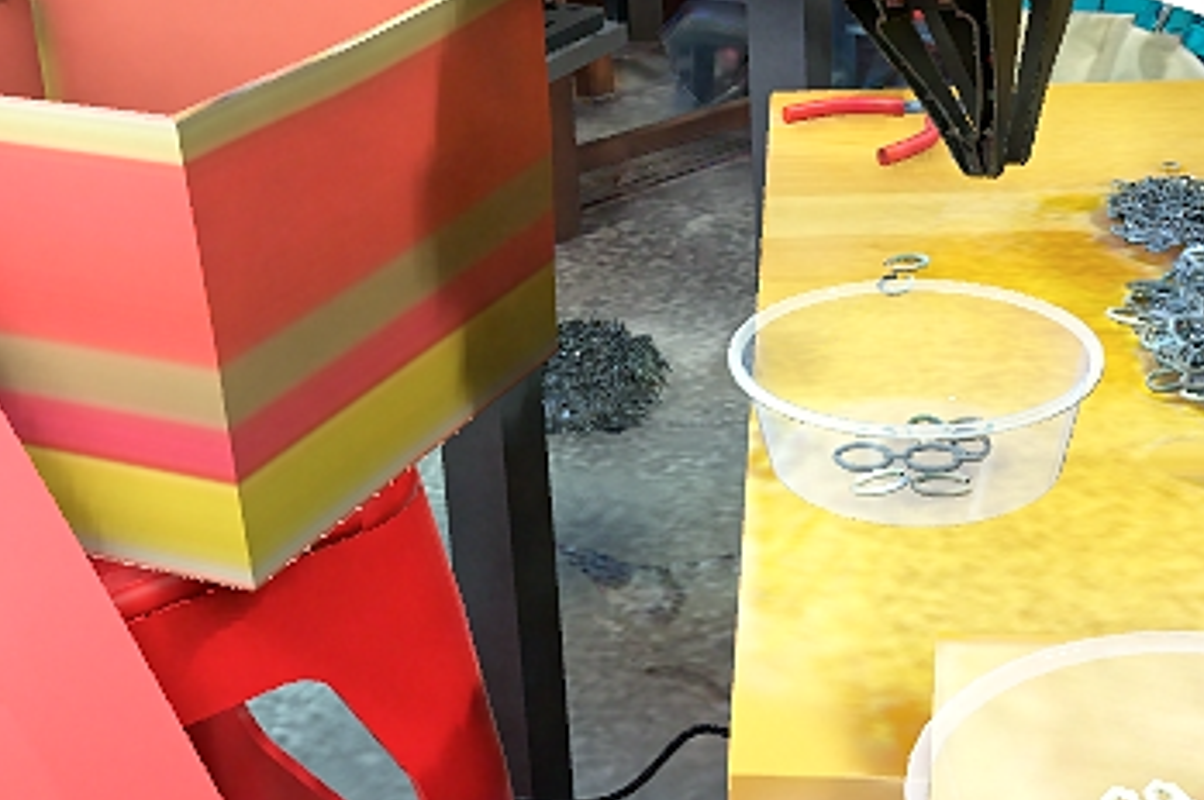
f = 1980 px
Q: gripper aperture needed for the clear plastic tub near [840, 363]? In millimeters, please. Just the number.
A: 98
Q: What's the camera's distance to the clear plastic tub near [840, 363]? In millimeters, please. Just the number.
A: 686
